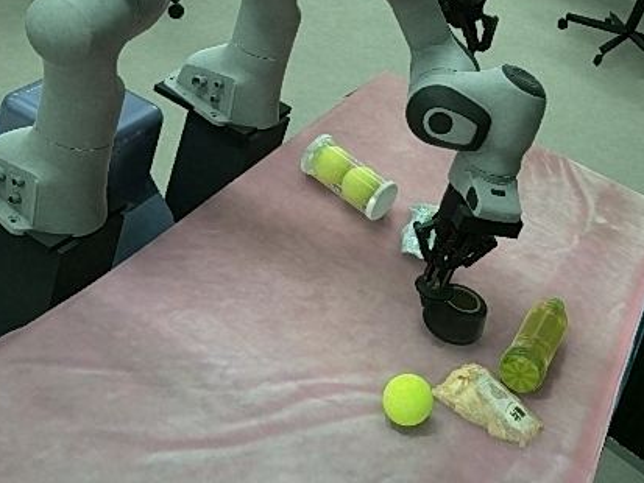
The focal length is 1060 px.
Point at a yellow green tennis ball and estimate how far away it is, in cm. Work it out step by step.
Location: (403, 393)
Edges: (408, 373), (408, 425)
Apparent size = 425 − 373 = 52 px
Real size ≈ 6.5 cm
Depth = focal length × real size ÷ apparent size = 1060 × 6.5 ÷ 52 = 132.5 cm
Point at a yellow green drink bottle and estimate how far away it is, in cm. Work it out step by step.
Location: (549, 334)
Edges: (515, 336), (553, 355)
Apparent size = √((553 − 515)² + (355 − 336)²) = 42 px
Real size ≈ 6.2 cm
Depth = focal length × real size ÷ apparent size = 1060 × 6.2 ÷ 42 = 156.5 cm
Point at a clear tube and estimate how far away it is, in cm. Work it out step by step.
Location: (336, 162)
Edges: (313, 149), (390, 207)
Apparent size = √((390 − 313)² + (207 − 149)²) = 96 px
Real size ≈ 16.6 cm
Depth = focal length × real size ÷ apparent size = 1060 × 16.6 ÷ 96 = 183.3 cm
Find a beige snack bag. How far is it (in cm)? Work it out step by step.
Location: (485, 396)
Edges: (450, 375), (534, 437)
Apparent size = √((534 − 450)² + (437 − 375)²) = 104 px
Real size ≈ 14.4 cm
Depth = focal length × real size ÷ apparent size = 1060 × 14.4 ÷ 104 = 146.8 cm
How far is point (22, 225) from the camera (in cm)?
147.9
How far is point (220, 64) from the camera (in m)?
1.909
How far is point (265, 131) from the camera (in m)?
1.957
